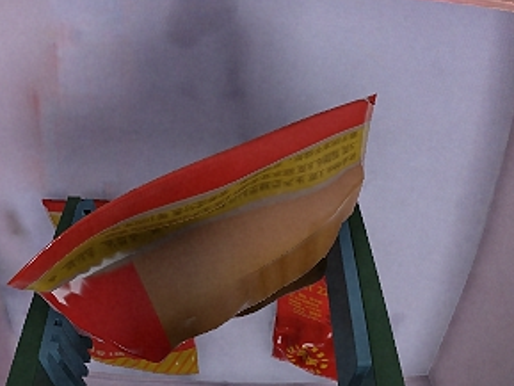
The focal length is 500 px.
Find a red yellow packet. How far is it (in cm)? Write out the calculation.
Pixel: (253, 248)
Edge pixels: (65, 318), (364, 163)
Size in the image = sqrt((364 - 65)^2 + (318 - 163)^2) = 337 px
True size: about 7.5 cm
Depth = focal length * true size / size in the image = 500 * 7.5 / 337 = 11.1 cm
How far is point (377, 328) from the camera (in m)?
0.100
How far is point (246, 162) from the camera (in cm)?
9.6
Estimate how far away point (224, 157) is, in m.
0.093
